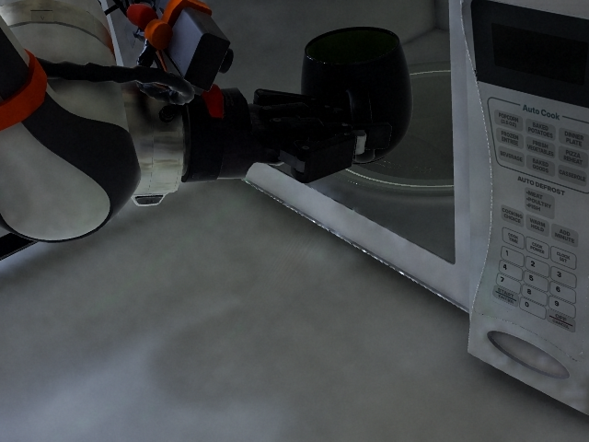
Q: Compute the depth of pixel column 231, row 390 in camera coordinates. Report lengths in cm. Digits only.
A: 62.2
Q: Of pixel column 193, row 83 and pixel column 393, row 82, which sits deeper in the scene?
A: pixel column 393, row 82
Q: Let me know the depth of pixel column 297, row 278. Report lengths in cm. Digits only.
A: 72.8
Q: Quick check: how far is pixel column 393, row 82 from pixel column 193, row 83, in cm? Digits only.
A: 22.5
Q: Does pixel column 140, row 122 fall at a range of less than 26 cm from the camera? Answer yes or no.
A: no
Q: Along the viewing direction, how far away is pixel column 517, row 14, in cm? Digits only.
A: 42.9
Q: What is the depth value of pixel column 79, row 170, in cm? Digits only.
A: 45.6
